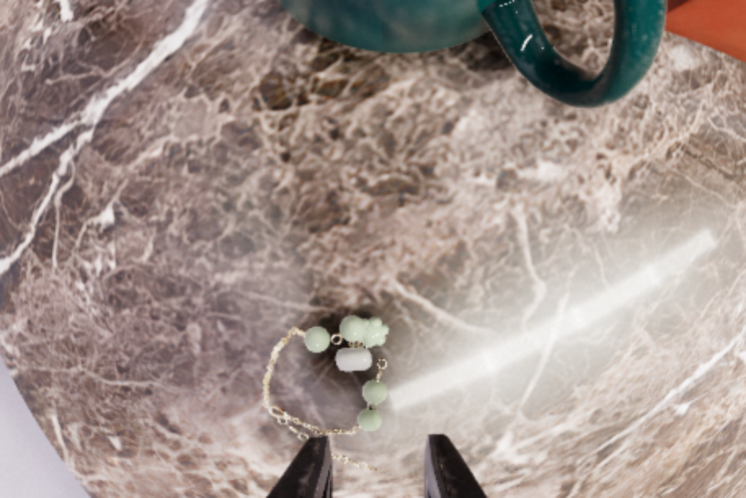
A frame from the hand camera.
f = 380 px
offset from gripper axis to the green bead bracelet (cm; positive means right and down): [-0.6, -1.2]
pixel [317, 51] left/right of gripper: left
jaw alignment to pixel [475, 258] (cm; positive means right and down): [+3.0, -3.9]
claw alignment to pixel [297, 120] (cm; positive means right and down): [-2.3, -7.9]
